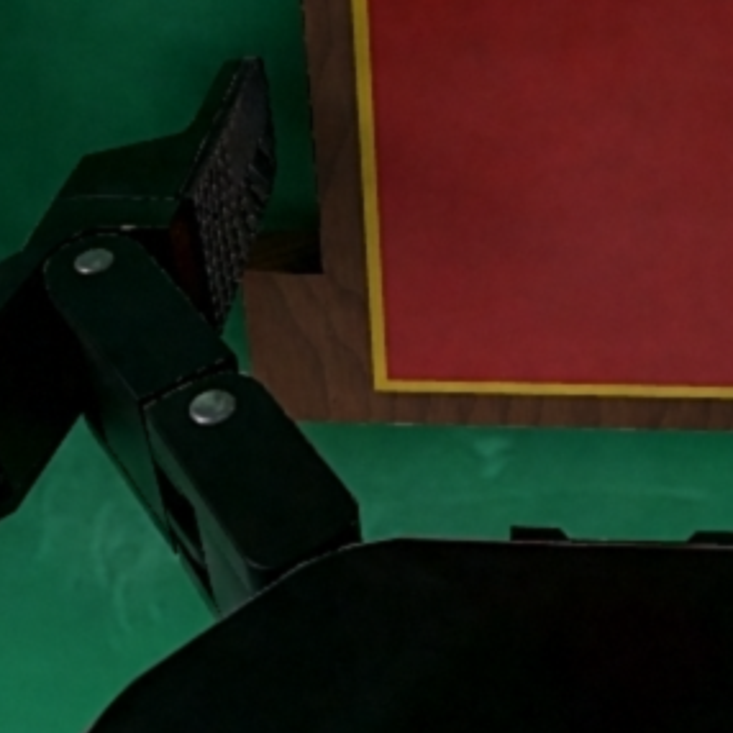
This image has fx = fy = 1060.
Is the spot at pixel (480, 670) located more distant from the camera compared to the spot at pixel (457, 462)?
no
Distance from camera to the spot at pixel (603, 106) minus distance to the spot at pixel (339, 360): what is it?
-3.1 cm
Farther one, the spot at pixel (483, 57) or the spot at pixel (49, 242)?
the spot at pixel (483, 57)
